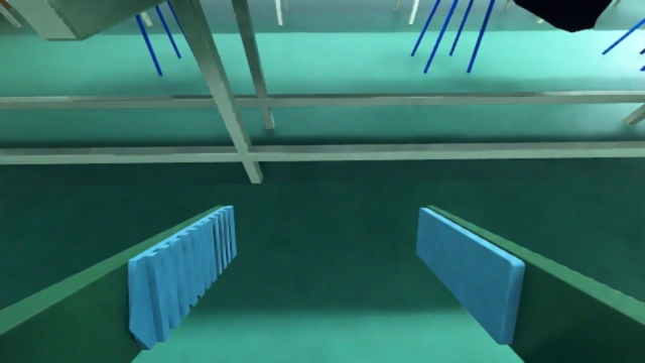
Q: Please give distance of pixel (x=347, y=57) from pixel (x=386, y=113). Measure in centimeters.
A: 76.5 centimeters
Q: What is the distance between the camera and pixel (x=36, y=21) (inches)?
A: 7.2 inches
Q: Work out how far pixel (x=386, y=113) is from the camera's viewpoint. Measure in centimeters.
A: 107.2 centimeters
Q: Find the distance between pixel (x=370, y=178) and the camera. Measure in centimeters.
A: 79.0 centimeters
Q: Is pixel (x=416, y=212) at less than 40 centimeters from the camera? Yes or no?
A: no
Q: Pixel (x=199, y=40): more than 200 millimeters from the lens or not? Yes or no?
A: yes
